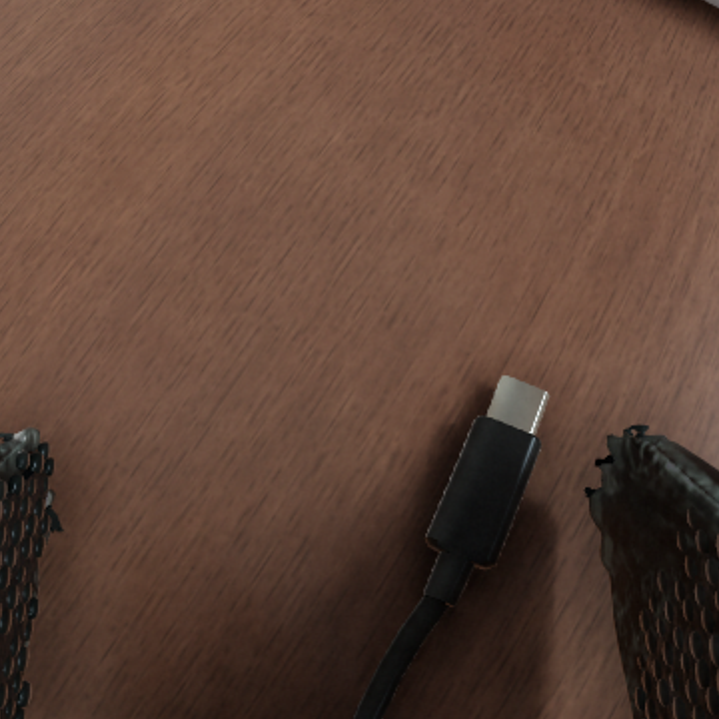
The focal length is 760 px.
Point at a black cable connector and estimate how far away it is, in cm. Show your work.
Pixel: (468, 528)
Opposite edges: (449, 479), (519, 507)
Size in the image = √((519 − 449)² + (507 − 479)²) = 75 px
Physical size ≈ 1.1 cm
Depth = focal length × physical size / size in the image = 760 × 1.1 / 75 = 11.1 cm
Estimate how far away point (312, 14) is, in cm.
15.3
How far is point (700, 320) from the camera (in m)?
0.123
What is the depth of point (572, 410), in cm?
11.8
